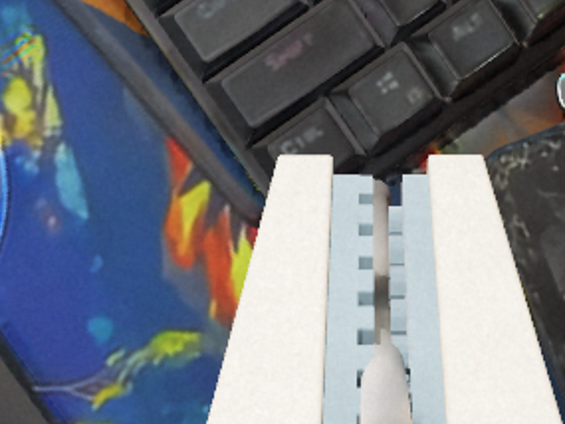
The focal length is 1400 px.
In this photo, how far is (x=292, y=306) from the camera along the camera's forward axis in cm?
9.1

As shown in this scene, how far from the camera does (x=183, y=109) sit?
36.5 cm

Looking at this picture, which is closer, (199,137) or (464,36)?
(464,36)

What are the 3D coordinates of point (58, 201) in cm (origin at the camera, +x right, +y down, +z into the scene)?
(-5.7, -0.3, 36.2)

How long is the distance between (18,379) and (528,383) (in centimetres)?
28.9

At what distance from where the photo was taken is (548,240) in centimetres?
35.9

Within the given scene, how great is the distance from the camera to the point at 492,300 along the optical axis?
3.57 inches

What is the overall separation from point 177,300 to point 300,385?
0.909ft

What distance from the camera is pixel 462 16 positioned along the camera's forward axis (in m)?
0.338

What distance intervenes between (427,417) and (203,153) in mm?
284

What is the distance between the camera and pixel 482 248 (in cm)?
9.6

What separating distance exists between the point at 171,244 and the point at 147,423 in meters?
0.045

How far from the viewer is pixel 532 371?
8.4cm

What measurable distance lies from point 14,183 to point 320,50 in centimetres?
8.8

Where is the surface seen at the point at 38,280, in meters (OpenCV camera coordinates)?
(-0.062, 0.017, 0.360)

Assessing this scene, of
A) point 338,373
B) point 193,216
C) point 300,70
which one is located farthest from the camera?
point 193,216

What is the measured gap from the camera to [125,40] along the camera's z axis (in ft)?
1.203

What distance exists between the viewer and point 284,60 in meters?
0.333

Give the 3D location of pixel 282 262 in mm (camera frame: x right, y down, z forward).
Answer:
(0, 3, 95)

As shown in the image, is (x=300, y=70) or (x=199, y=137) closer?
(x=300, y=70)

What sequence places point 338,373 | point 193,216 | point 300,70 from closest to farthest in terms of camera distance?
point 338,373
point 300,70
point 193,216

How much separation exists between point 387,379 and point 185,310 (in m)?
0.280

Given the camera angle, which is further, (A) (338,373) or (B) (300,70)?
(B) (300,70)
